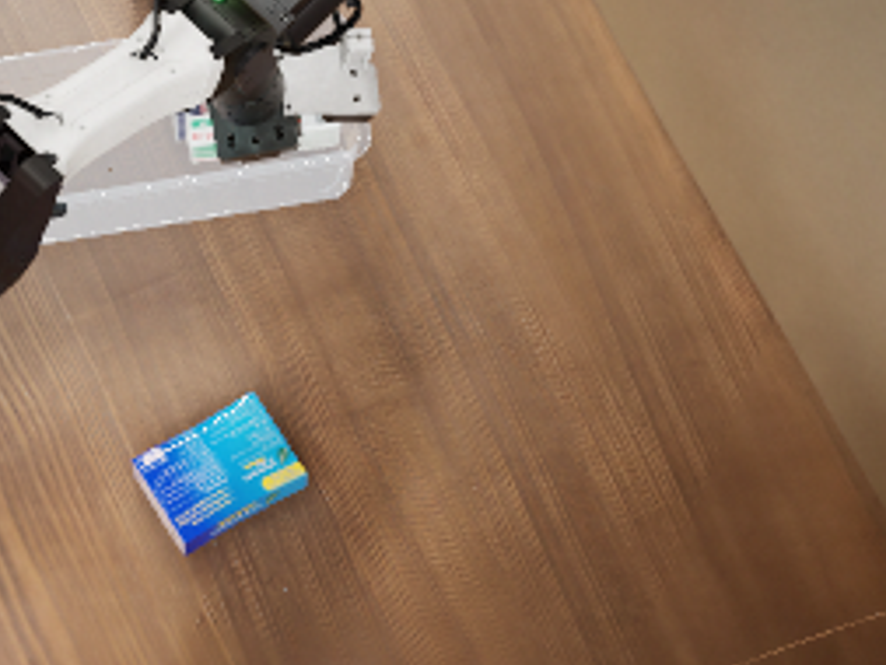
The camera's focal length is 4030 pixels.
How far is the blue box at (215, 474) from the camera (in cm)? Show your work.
Actual size ≈ 11.6 cm
Edges: (154, 510), (283, 436)
Apparent size = √((283 - 154)² + (510 - 436)²) = 149 px
Depth = focal length · actual size / apparent size = 4030 · 11.6 / 149 = 313.7 cm
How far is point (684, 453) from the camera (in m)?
3.18
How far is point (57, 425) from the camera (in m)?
3.17
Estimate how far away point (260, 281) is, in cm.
321.8
